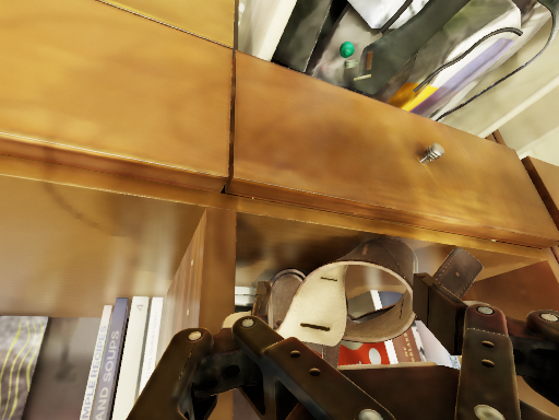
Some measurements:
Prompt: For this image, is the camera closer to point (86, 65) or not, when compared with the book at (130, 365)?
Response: yes

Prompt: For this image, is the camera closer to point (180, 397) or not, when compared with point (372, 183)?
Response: yes

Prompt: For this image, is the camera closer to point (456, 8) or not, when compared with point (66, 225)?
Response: no

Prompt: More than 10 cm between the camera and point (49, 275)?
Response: yes

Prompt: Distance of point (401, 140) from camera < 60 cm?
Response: yes

